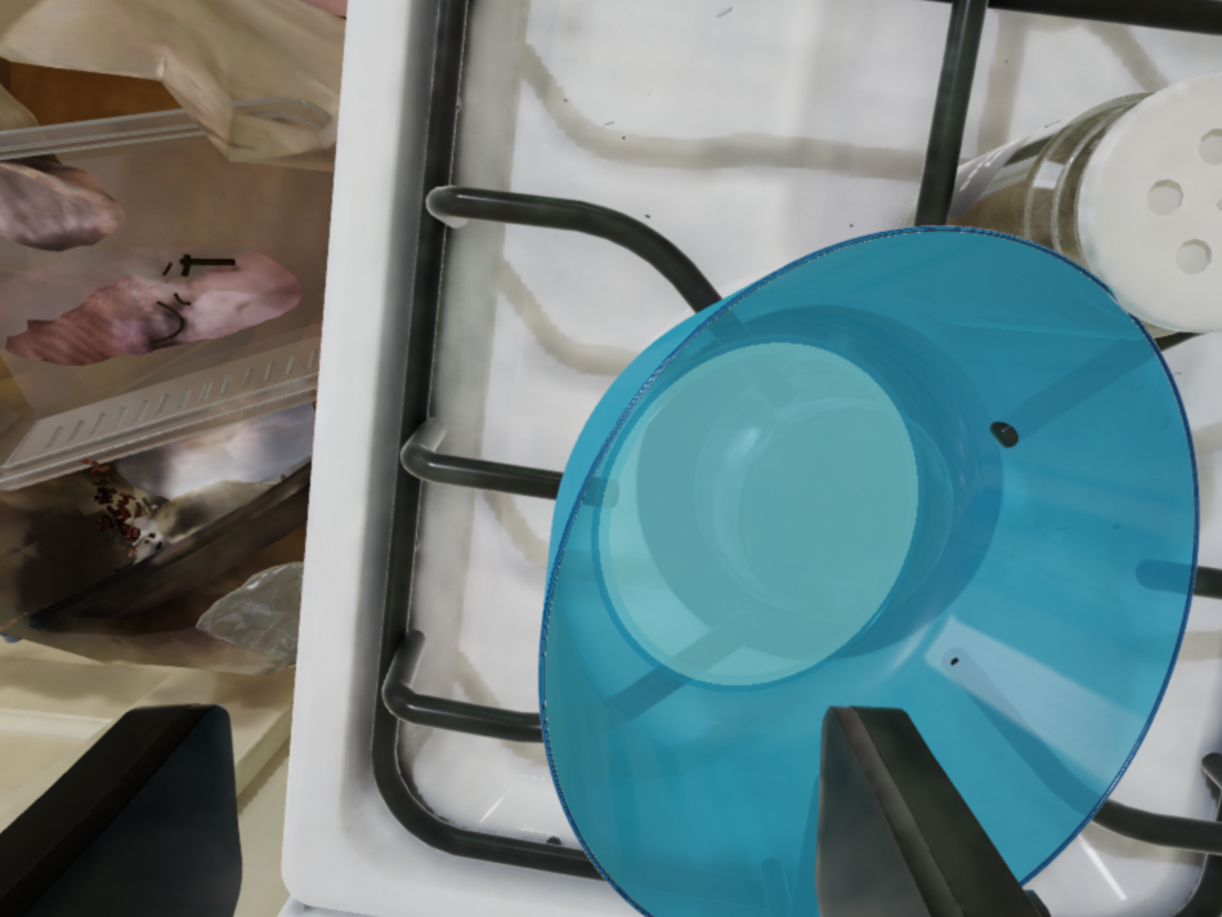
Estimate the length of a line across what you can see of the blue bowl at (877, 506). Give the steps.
Real size ~ 12.2 cm
Opposite edges: (540, 723), (1195, 455)
Apparent size = sqrt((1195 - 540)**2 + (723 - 455)**2) = 708 px
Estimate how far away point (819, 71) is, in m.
0.200
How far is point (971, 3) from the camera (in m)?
0.148
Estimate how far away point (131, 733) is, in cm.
6.1
